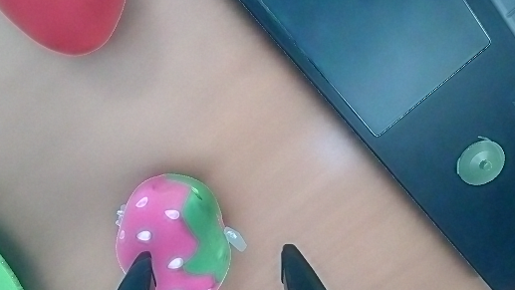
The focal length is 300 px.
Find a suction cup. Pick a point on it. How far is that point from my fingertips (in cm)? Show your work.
Where the fingertips would meet: at (247, 251), depth ≈ 12.5 cm
Suction cup: at (486, 161), depth ≈ 17.1 cm
Ahead = object depth - fingertip depth = 17.1 - 12.5 = 4.6 cm
Right of the fingertips ≈ 13.2 cm
Down from the fingertips ≈ -3.1 cm
Straight-line distance = √(ahead² + right² + down²) = √(4.6² + 13.2² + (-3.1)²) = 14.3 cm
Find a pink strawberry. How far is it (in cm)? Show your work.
Pixel: (186, 257)
Edges: (129, 197), (223, 281)
Apparent size = √((223 - 129)² + (281 - 197)²) = 126 px
Physical size ≈ 6.9 cm
Distance = focal length · physical size / apparent size = 300 · 6.9 / 126 = 16.4 cm
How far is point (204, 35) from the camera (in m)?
0.168
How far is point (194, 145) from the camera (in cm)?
18.4
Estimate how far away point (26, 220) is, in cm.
19.2
